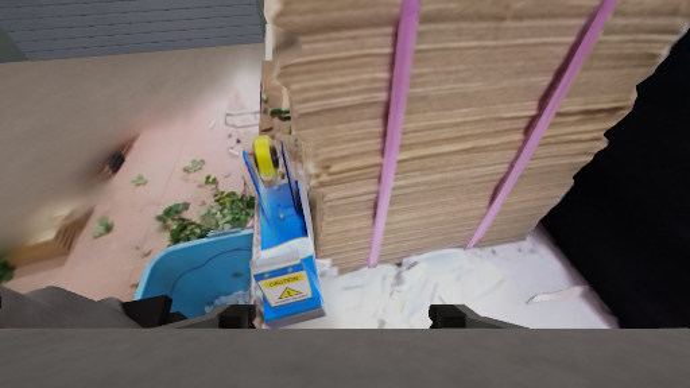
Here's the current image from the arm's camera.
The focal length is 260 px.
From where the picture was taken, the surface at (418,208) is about 26 cm away.
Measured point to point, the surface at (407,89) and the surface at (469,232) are 21 cm apart.
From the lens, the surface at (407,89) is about 17 cm away.
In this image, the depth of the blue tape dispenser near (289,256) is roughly 21 cm.
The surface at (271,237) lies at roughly 32 cm from the camera.
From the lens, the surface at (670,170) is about 23 cm away.
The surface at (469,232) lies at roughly 31 cm from the camera.
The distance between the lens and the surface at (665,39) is 18 cm.
